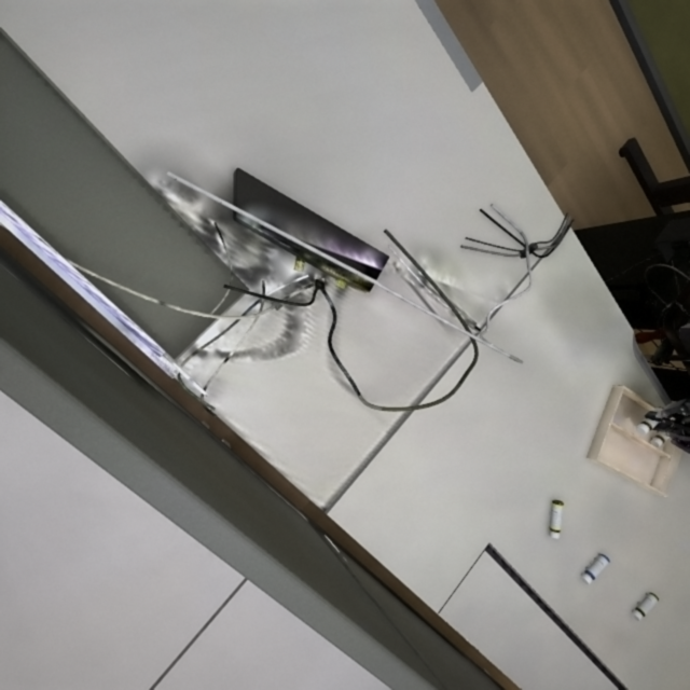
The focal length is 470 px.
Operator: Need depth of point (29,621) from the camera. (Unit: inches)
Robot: 25.8
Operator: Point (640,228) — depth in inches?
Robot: 65.8
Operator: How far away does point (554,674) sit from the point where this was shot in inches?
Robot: 42.9
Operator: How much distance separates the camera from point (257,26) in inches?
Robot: 28.3
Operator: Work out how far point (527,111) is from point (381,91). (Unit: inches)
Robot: 51.7
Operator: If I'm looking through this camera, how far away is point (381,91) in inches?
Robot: 31.9
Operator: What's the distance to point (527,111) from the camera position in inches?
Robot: 72.8
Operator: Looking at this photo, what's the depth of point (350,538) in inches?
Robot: 65.7
